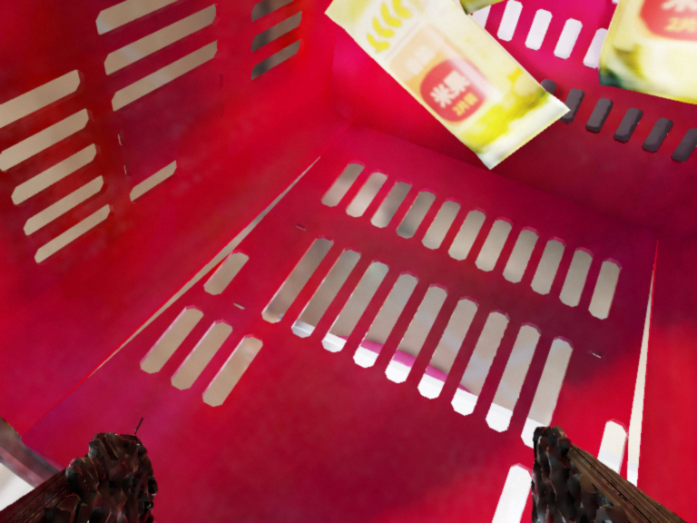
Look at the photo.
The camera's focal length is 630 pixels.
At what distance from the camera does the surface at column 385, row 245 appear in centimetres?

Estimated at 25.4 cm.

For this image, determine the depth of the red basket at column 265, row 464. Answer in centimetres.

19.5 cm.

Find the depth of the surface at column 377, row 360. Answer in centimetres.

The camera is 22.1 cm from the surface at column 377, row 360.

